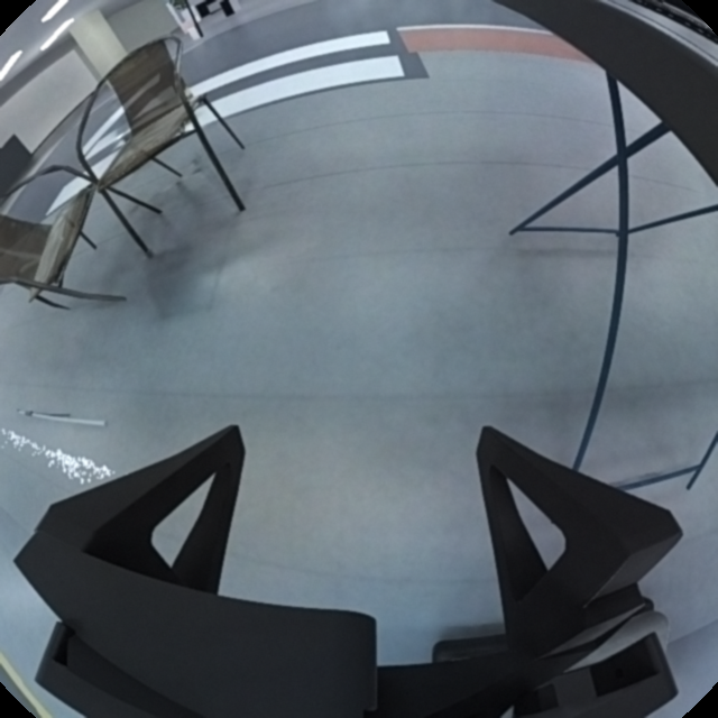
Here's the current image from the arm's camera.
**What distance is pixel column 206, row 579 from the camera at, in metres? Just the number.**
0.080

**What distance is pixel column 669, row 219 from the camera at, in metres? Just the number.**
0.503

**What distance is pixel column 152, row 670 from the camera at, in metres? Just the number.**
0.025

**What distance is pixel column 512, row 462 from the camera at, in metres? Just the number.**
0.088

**What distance is pixel column 123, row 521 from the camera at, in metres? Just the number.**
0.051

